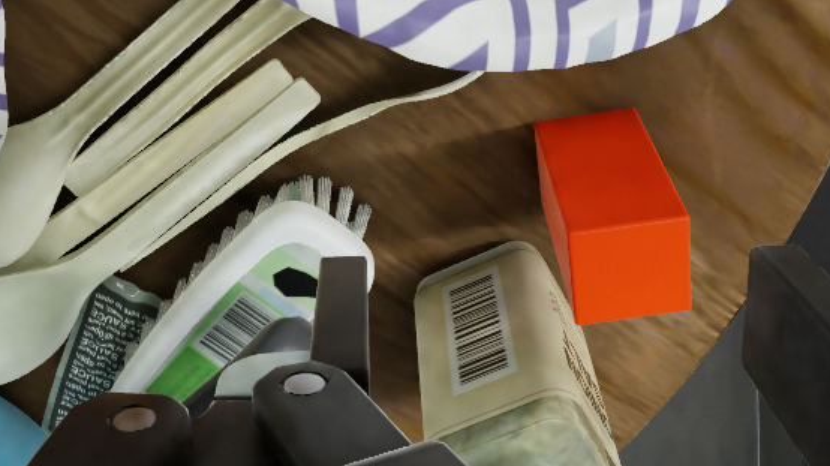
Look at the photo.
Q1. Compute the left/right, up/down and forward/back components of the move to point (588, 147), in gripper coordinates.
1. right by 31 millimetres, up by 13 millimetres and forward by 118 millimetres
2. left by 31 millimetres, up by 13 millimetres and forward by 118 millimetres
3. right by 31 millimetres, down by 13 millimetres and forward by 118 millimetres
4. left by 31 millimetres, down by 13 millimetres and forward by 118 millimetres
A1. 3

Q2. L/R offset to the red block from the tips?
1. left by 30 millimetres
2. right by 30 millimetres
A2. 2

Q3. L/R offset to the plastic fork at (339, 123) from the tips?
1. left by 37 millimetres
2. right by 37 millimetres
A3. 1

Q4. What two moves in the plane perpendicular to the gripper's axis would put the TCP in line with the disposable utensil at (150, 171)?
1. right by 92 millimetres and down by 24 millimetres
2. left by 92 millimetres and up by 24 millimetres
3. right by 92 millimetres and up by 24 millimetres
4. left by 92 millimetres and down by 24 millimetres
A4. 4

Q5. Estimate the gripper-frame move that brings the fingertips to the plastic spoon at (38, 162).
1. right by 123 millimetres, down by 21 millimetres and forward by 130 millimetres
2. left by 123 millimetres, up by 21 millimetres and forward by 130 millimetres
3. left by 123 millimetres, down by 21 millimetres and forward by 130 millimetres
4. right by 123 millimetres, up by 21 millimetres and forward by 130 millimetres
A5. 3

